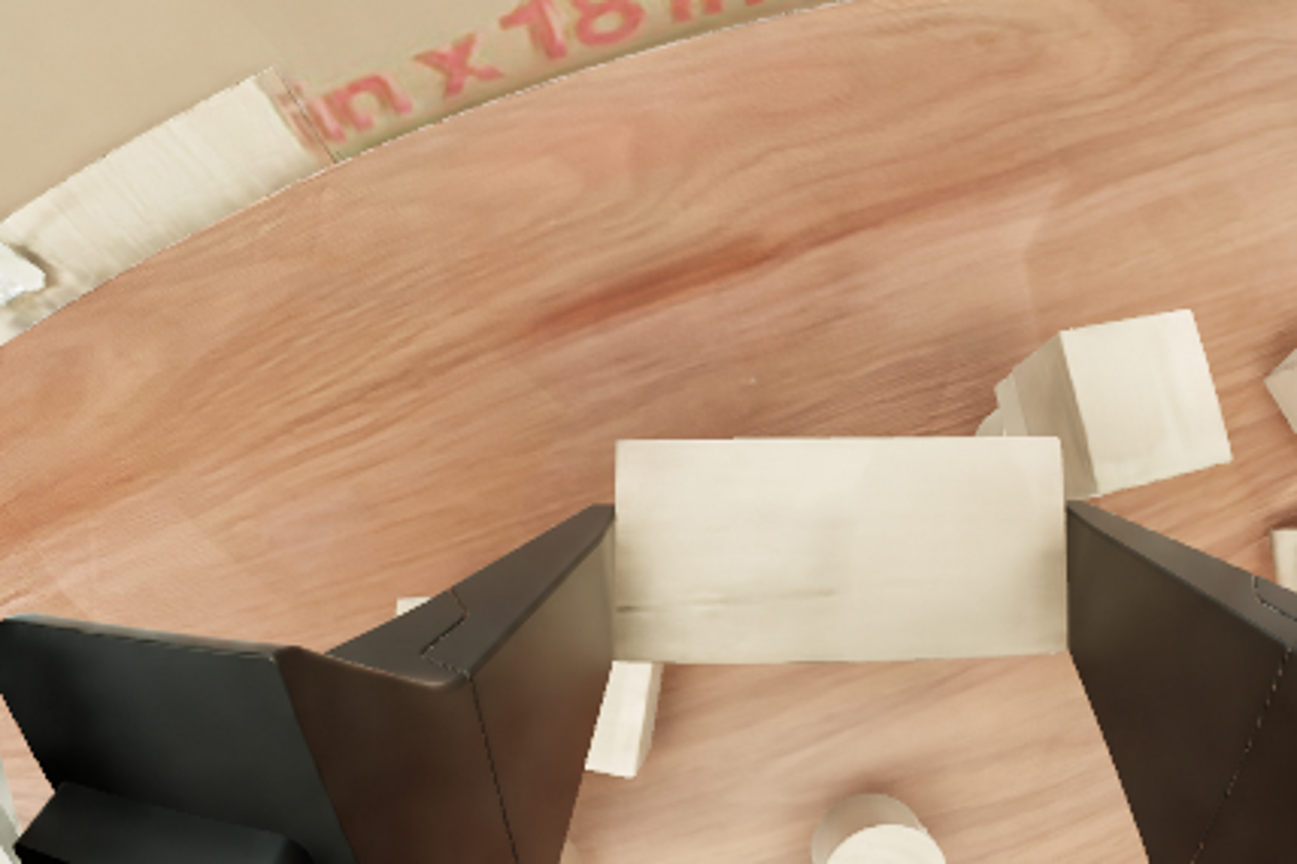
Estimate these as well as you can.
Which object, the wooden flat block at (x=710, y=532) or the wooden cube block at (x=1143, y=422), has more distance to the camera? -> The wooden cube block
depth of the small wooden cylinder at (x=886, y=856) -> 162 mm
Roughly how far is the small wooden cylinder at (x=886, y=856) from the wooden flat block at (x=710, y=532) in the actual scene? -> 104 mm
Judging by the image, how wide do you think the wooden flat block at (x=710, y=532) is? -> 29 mm
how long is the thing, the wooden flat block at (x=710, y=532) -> 60 mm
